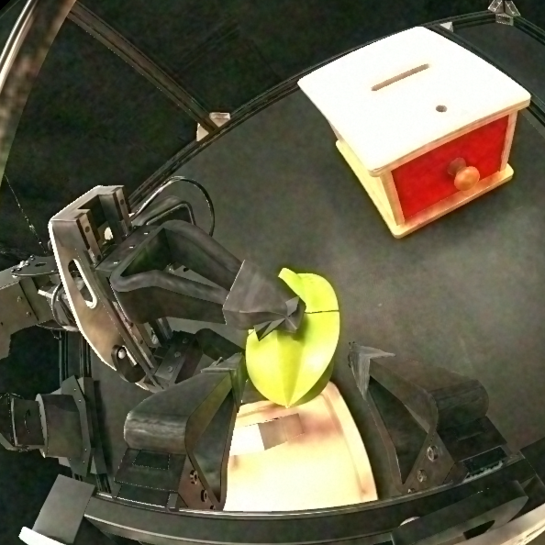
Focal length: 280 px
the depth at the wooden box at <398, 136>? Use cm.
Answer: About 15.9 centimeters
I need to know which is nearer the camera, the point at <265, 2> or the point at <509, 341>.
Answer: The point at <509, 341>
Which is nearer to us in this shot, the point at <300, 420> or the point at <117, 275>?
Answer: The point at <117, 275>
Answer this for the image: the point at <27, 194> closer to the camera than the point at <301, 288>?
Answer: No
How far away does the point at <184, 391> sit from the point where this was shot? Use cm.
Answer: About 8.8 centimeters
